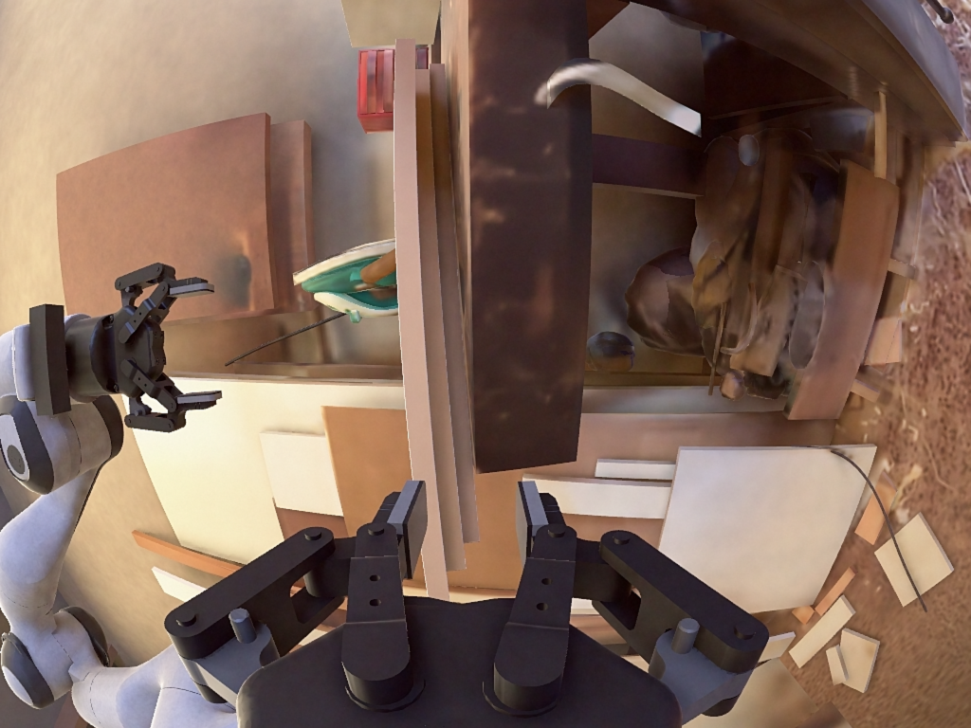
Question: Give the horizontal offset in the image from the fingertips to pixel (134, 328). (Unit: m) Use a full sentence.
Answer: The TCP must translate sideways to align with pixel (134, 328), by 0.298 metres to the left.

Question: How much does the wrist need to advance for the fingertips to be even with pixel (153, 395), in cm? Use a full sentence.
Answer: The approach-axis offset between the TCP and pixel (153, 395) is 12.9 centimetres.

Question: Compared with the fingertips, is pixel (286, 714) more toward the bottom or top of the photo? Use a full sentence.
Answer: Pixel (286, 714) is nearer the bottom of the photo than the fingertips.

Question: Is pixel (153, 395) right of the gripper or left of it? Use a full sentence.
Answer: From the hand's current position, pixel (153, 395) is to the left.

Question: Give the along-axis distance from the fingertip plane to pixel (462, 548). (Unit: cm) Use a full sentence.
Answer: The along-axis distance from the fingertips to pixel (462, 548) works out to 12.1 centimetres.

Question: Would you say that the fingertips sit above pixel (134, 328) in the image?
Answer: No.

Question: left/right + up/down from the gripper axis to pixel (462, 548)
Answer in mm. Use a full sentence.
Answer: The sideways and vertical offset from the gripper's axis to pixel (462, 548) is 11 millimetres to the left and 98 millimetres down.

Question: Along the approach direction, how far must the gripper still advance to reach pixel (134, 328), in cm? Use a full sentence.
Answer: The gripper's remaining advance to be level with pixel (134, 328) is 13.0 centimetres.

